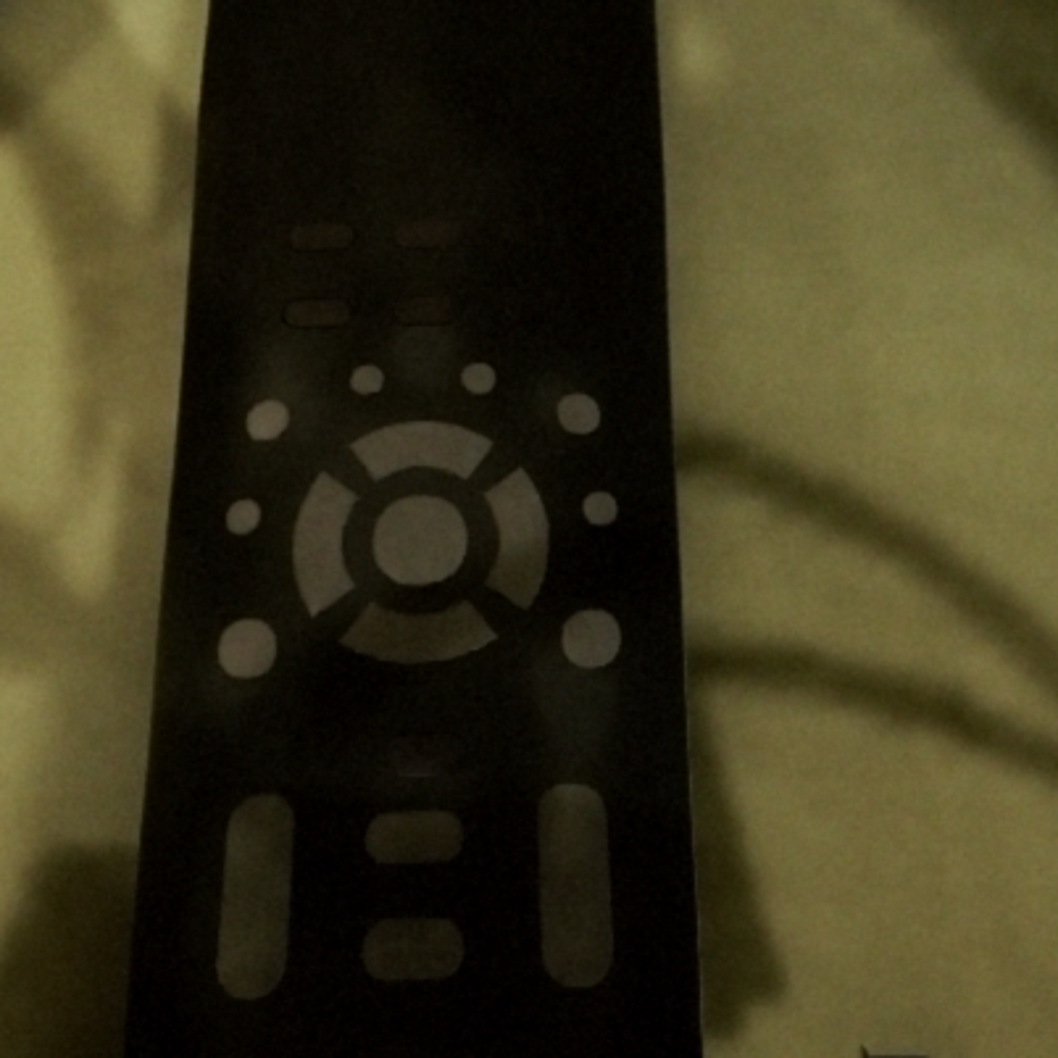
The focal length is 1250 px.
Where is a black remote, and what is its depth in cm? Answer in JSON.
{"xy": [364, 769], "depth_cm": 12.2}
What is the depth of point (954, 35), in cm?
19.0
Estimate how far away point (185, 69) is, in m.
0.19
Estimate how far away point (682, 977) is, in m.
0.12
